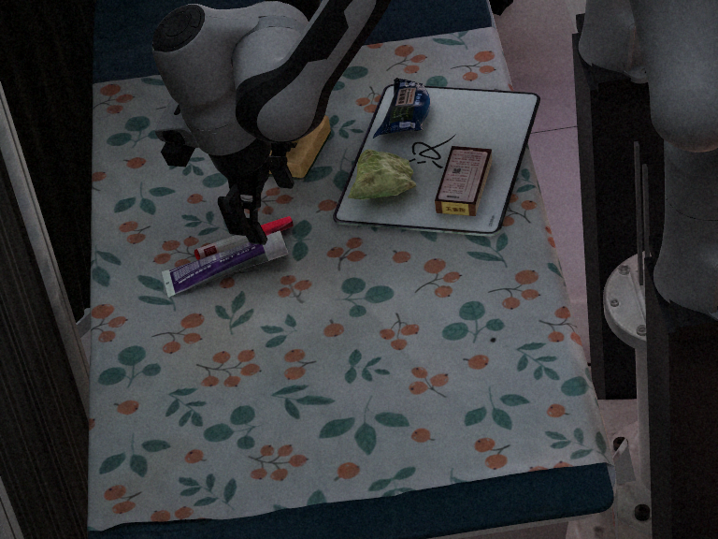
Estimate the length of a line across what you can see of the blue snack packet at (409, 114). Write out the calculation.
Actual size ~ 5.6 cm
Edges: (388, 107), (424, 120)
Apparent size = sqrt((424 - 388)**2 + (120 - 107)**2) = 38 px
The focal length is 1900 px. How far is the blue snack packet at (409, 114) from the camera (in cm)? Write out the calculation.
Distance from the camera = focal length * actual size / apparent size = 1900 * 5.6 / 38 = 280.0 cm
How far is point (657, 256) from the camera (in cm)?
239.1
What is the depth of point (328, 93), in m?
2.109
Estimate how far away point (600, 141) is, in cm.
275.7
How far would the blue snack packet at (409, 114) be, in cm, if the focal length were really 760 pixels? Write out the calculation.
Distance from the camera = focal length * actual size / apparent size = 760 * 5.6 / 38 = 112.0 cm
